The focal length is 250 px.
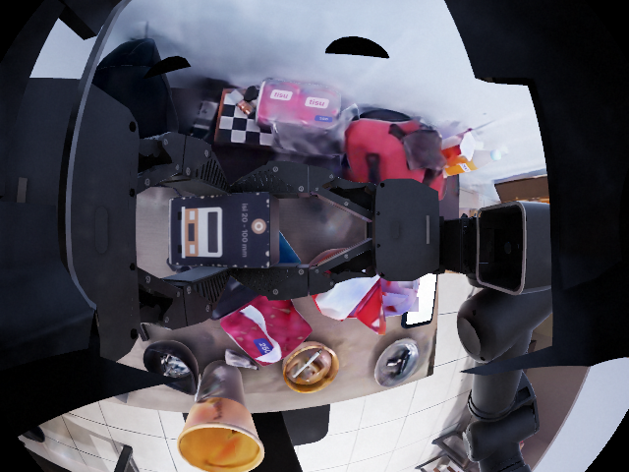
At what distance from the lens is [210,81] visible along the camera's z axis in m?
0.555

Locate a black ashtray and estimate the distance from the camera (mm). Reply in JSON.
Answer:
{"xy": [188, 387], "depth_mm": 295}

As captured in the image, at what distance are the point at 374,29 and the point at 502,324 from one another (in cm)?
51.3

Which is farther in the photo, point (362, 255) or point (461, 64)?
point (461, 64)

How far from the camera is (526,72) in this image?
1.1cm

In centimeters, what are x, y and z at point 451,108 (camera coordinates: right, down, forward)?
(39.8, -37.0, 57.5)

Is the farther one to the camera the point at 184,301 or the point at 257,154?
the point at 257,154

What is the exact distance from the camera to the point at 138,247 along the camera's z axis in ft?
1.008

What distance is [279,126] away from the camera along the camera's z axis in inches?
21.16

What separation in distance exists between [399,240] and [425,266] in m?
0.030

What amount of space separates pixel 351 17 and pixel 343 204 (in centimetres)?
39.9

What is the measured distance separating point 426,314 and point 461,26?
1.723ft

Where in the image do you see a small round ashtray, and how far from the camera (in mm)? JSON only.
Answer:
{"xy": [328, 359], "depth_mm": 399}

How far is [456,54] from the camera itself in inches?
14.11

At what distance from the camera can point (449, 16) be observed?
264mm

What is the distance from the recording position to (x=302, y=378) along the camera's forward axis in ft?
1.261

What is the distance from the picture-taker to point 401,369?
1.463 ft

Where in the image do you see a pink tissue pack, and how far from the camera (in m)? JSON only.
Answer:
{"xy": [298, 130], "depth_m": 0.547}

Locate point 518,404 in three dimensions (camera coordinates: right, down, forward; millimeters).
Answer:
(307, 253, 218)

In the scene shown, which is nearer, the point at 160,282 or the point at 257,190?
the point at 160,282

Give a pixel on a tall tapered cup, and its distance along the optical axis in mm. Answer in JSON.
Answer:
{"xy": [220, 442], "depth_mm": 231}
